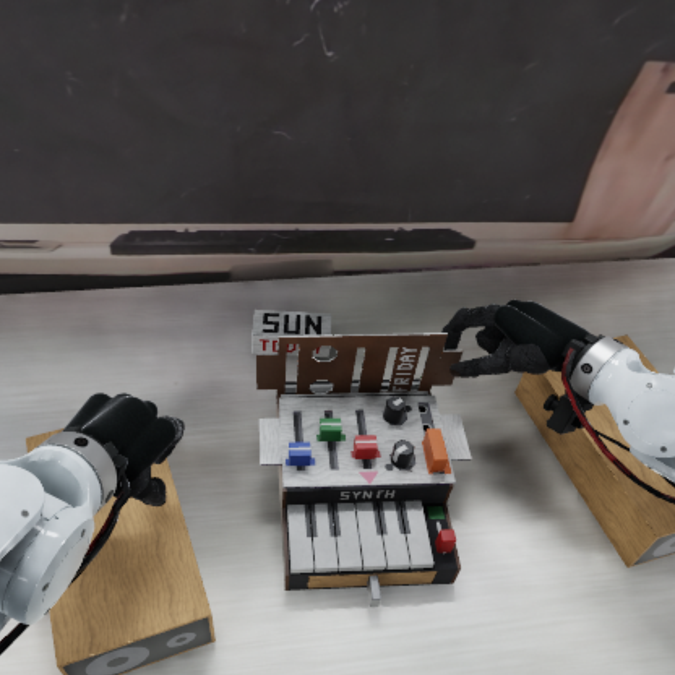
What's the distance between the synth at pixel (341, 536) and the spot at (111, 557)?
Options: 41.9 cm | 24.6 cm
24.6 cm
Could you tell me how far apart the spot at (44, 482) and the brown panel at pixel (438, 361) really are?
Options: 222.8 cm | 134.0 cm | 80.6 cm | 48.5 cm
48.5 cm
Estimate how far from the lens the synth at pixel (341, 536) is.
Options: 133.0 cm | 42.4 cm | 75.1 cm | 235.4 cm
75.1 cm
Which one is less deep in the scene, the spot at (182, 132) or the spot at (580, 393)?
Options: the spot at (182, 132) | the spot at (580, 393)
the spot at (580, 393)
Out of the spot at (44, 482) and the brown panel at pixel (438, 361), which is closer in?
Options: the brown panel at pixel (438, 361) | the spot at (44, 482)
the spot at (44, 482)
how far is the spot at (437, 8) from the spot at (580, 393) in real life
Options: 82.2 cm | 50.2 cm
50.2 cm
